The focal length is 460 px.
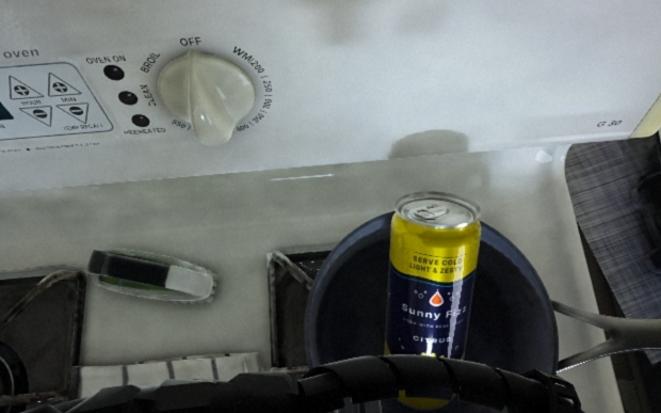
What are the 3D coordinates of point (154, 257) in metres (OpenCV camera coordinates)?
(-0.155, 0.045, 0.411)

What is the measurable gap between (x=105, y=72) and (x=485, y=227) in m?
0.252

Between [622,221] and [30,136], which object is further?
[622,221]

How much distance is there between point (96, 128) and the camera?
0.277 metres

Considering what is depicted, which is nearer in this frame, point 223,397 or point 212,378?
point 223,397

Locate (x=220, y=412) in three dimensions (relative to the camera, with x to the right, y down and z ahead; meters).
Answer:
(-0.022, 0.041, 0.094)

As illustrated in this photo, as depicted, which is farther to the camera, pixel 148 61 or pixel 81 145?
pixel 81 145

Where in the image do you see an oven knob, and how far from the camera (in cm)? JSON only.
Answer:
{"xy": [195, 96], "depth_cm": 23.2}

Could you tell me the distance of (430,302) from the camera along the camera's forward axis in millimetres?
286

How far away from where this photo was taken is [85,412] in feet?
0.296

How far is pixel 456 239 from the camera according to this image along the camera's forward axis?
270 mm

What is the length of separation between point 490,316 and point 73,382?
1.171 ft

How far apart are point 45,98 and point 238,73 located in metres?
0.109

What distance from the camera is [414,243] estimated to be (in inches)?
10.85

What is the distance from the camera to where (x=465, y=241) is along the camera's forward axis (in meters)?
0.272

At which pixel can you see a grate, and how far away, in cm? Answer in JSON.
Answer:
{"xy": [27, 300], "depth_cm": 39.8}

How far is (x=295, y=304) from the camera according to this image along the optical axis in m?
0.438

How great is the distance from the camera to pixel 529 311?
33.3cm

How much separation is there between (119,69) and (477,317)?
1.027 ft
